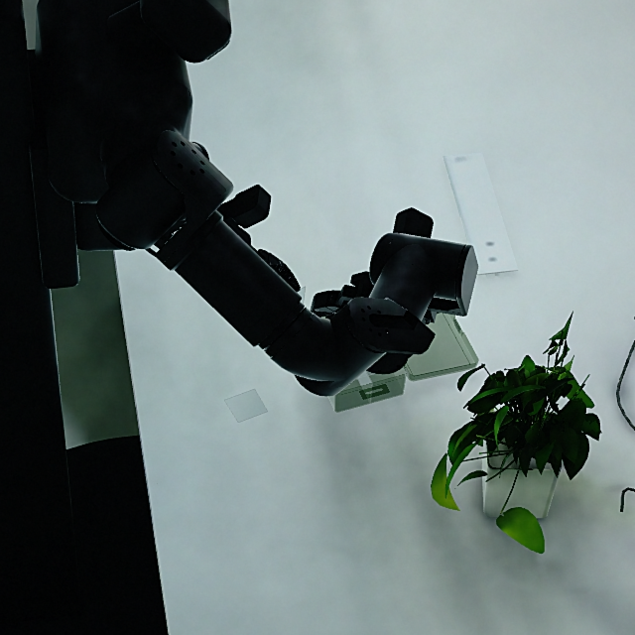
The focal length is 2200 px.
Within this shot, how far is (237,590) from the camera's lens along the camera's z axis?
121.00 inches

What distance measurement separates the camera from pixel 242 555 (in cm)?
311.3

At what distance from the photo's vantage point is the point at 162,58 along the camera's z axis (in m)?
2.728

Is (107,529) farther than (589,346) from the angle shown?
Yes

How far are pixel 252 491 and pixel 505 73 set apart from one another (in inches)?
38.85

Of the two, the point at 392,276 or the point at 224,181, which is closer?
the point at 224,181

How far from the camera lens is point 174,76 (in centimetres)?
271.3

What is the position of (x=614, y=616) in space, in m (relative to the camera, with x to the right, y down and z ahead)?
(0.414, 0.417, 3.065)

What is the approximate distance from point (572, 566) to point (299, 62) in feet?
3.625

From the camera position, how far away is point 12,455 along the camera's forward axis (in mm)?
3249

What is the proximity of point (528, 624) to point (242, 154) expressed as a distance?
997 mm

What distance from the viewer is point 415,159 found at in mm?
3636

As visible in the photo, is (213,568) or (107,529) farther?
(107,529)

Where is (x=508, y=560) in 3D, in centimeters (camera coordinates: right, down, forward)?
(27.1, 34.5, 312.1)

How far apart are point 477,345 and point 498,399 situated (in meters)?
0.369

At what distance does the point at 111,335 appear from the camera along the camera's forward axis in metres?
4.332

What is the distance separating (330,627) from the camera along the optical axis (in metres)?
3.039
